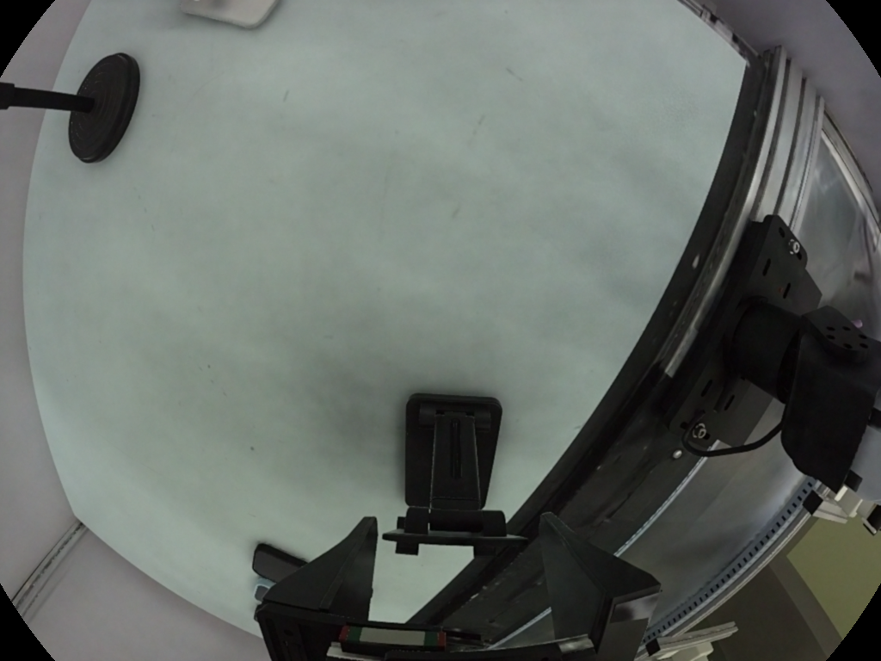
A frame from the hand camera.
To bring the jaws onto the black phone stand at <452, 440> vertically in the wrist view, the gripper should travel 4.3 cm up.
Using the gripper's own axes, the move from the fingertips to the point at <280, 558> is 19.3 cm left, 14.3 cm down and 16.4 cm forward.
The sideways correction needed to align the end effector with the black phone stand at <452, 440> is 0.2 cm left.
